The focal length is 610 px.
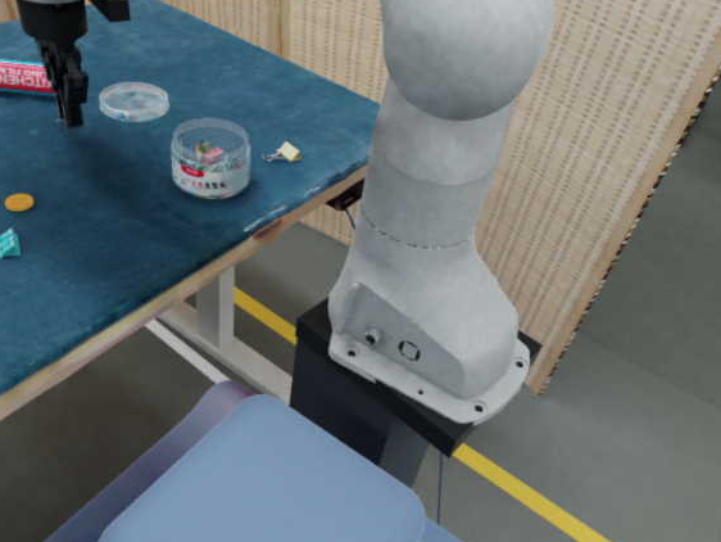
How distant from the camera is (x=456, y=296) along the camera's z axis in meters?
0.56

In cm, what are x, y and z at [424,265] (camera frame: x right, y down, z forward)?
(5.6, -0.5, 54.2)

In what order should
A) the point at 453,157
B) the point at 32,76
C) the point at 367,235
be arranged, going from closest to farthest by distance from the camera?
1. the point at 453,157
2. the point at 367,235
3. the point at 32,76

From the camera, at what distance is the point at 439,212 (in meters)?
0.51

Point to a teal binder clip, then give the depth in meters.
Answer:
(7, 247), 0.669 meters

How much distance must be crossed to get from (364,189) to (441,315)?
0.436 feet

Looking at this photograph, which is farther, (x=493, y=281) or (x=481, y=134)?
(x=493, y=281)

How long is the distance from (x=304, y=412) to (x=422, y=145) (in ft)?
1.29

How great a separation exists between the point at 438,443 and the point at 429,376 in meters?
0.06

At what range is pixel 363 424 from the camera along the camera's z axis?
2.187ft

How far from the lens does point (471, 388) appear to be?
569mm

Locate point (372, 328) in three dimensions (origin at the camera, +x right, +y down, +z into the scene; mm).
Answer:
(12, 55, 586)

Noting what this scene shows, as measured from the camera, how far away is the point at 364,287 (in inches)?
22.29

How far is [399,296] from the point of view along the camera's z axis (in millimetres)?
557

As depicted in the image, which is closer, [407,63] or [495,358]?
[407,63]

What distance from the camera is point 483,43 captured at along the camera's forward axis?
13.50 inches

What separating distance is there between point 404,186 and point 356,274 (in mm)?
110

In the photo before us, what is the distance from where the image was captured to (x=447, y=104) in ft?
1.23
